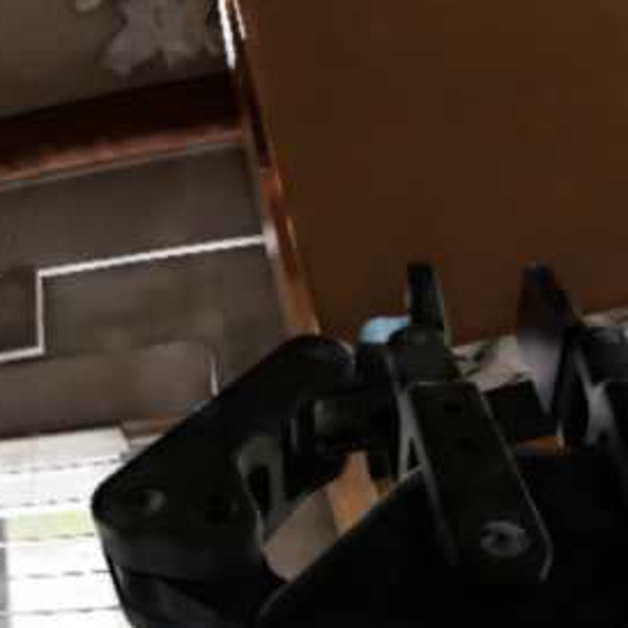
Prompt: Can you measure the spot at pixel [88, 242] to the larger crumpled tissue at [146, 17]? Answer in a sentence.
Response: It's about 38 cm.

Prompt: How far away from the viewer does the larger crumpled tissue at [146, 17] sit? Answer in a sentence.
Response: It's 85 cm away.

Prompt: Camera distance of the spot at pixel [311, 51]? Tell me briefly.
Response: Looks like 29 cm.

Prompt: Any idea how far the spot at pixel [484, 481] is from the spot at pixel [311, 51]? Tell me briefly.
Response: Around 25 cm, point to point.

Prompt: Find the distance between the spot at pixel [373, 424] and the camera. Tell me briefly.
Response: Depth: 12 cm.

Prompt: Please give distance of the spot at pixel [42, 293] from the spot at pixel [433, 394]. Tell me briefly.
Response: Around 102 cm, point to point.

